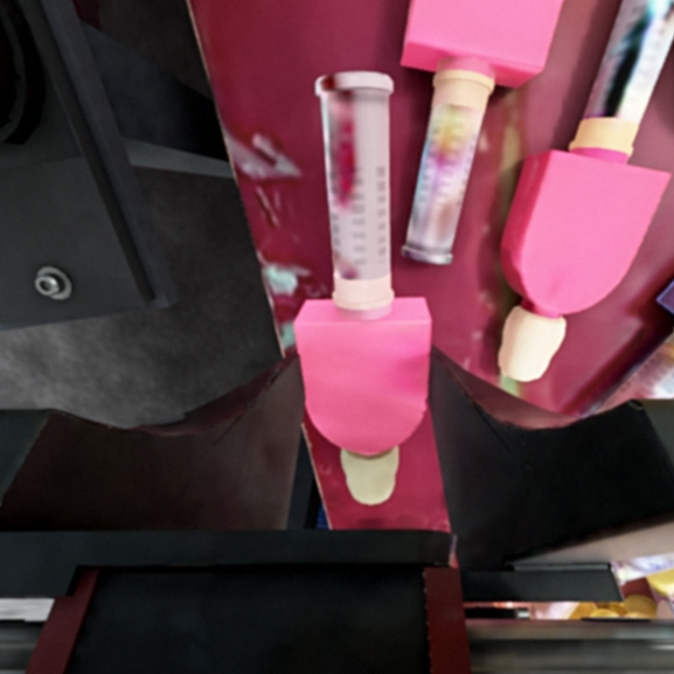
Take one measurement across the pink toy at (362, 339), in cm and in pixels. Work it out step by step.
True size ~ 16.5 cm
Edge pixels: (362, 72), (362, 503)
Apparent size = 503 - 72 = 431 px
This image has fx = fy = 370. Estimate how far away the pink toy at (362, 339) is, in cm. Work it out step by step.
Distance from the camera = focal length * true size / apparent size = 370 * 16.5 / 431 = 14.2 cm
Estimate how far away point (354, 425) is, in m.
0.15
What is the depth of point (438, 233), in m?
0.15
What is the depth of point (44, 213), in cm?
16.1
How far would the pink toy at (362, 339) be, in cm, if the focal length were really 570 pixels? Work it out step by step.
Distance from the camera = focal length * true size / apparent size = 570 * 16.5 / 431 = 21.8 cm
